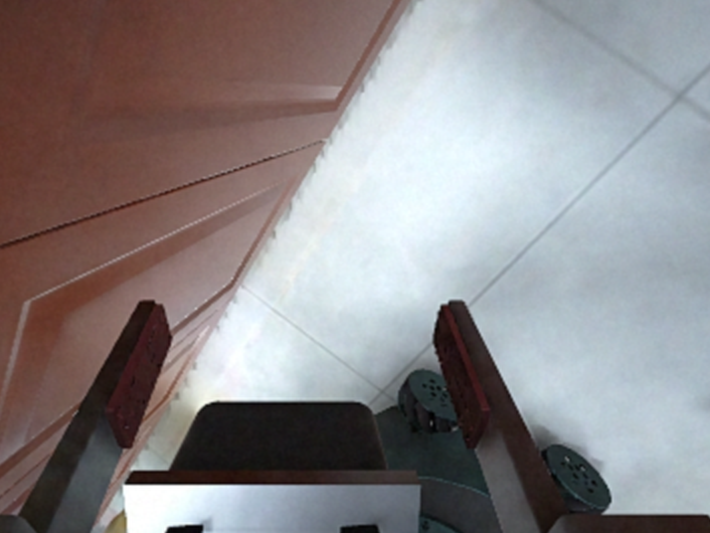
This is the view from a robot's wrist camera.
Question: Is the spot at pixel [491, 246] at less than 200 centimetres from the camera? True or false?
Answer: true

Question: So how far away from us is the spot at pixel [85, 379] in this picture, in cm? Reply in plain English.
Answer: It's roughly 43.5 centimetres from the lens.

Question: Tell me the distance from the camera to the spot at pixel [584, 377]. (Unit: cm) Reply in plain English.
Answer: 91.2 centimetres, roughly.

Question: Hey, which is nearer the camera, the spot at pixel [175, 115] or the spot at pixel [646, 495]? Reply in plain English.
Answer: The nearer one is the spot at pixel [175, 115].

